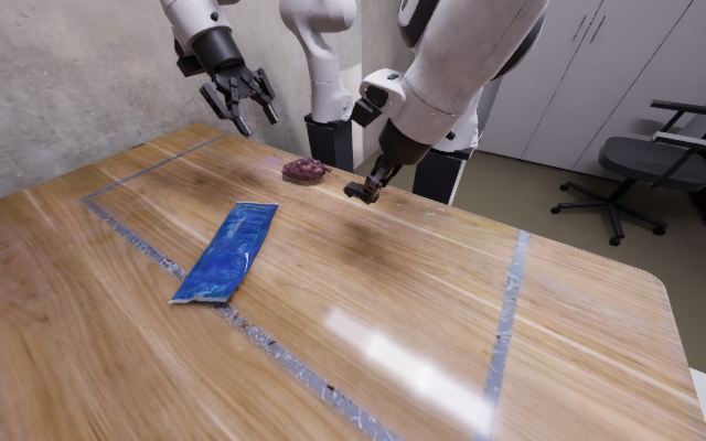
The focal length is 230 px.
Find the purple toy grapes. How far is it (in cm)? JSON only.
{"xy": [308, 170], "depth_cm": 62.8}
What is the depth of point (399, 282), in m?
0.432
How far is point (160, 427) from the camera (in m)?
0.298
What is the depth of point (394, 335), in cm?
36.7
